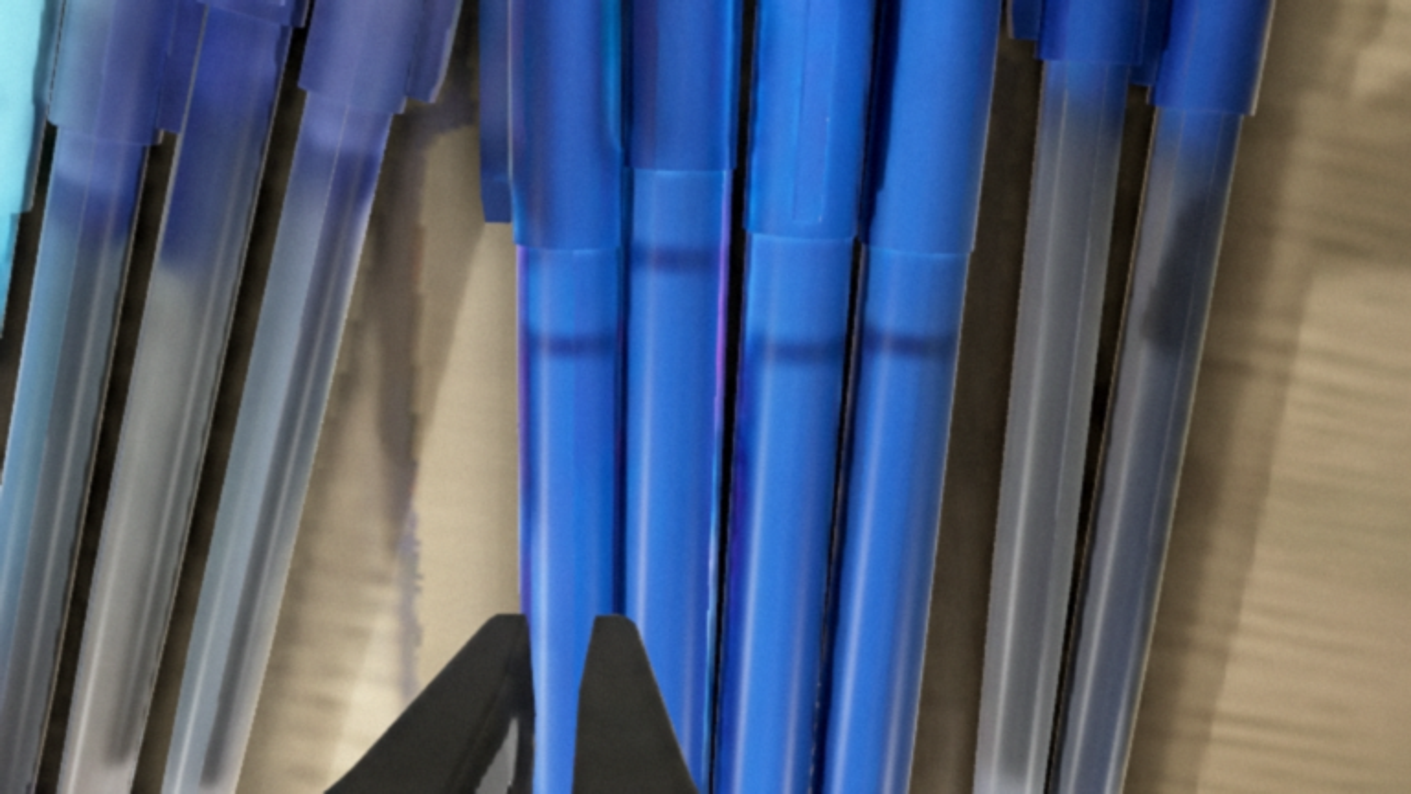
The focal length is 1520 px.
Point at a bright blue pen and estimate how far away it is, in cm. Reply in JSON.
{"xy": [906, 100], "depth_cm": 15.9}
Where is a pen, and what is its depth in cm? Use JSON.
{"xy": [68, 329], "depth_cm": 16.3}
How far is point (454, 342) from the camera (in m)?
0.17
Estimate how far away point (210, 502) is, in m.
0.18
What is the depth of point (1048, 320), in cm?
16.6
